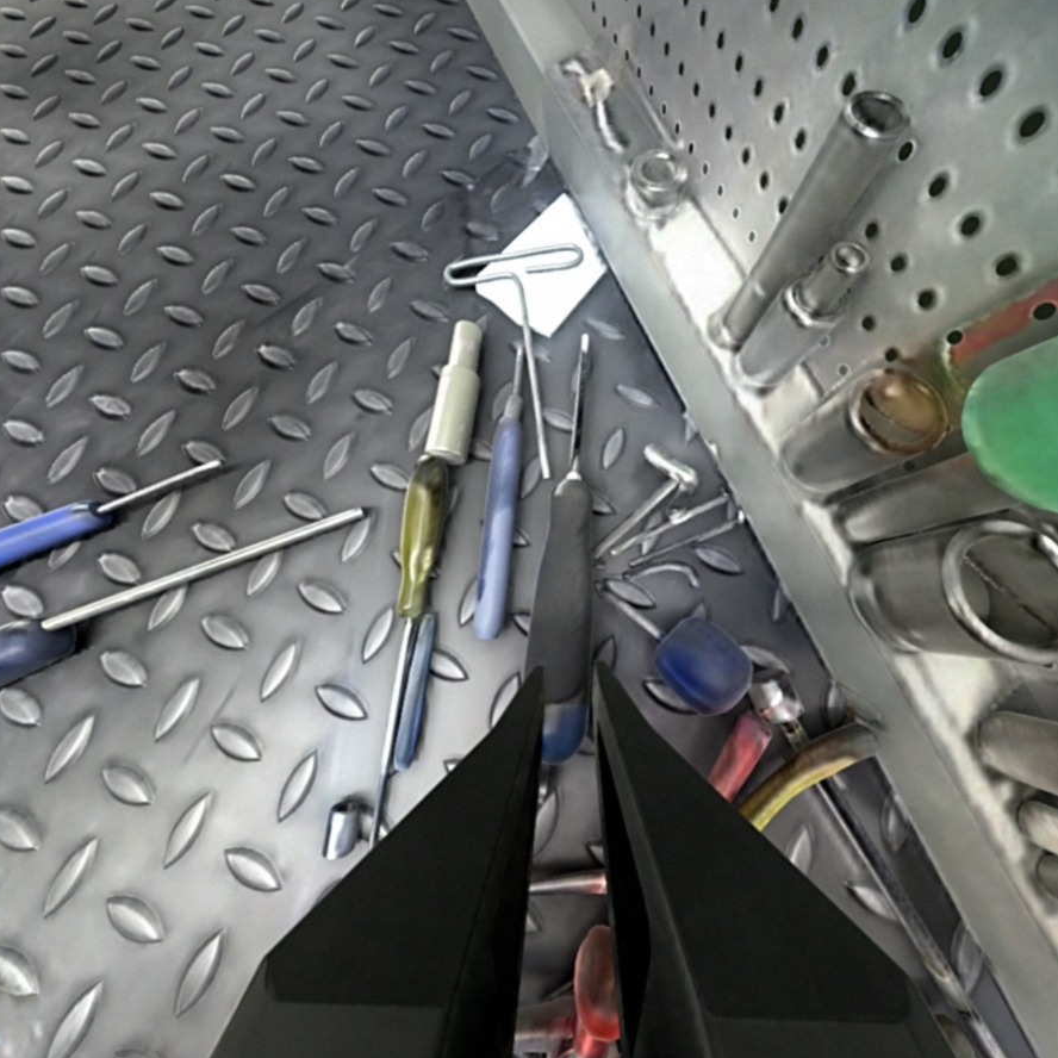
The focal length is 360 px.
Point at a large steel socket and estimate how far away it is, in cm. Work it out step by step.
Position in the image: (915, 609)
Opposite edges: (964, 656), (979, 520)
Size in pixels = sqrt((979 - 964)^2 + (656 - 520)^2) = 137 px
Real size: about 4.1 cm
Depth = focal length * real size / size in pixels = 360 * 4.1 / 137 = 10.8 cm
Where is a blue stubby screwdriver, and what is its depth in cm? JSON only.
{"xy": [702, 652], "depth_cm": 13.9}
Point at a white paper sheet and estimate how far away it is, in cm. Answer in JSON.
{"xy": [545, 305], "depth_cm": 21.4}
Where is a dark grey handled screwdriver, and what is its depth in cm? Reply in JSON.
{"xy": [574, 502], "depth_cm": 16.4}
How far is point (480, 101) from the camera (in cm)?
26.4
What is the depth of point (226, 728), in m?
0.159
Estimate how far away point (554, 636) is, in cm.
14.4
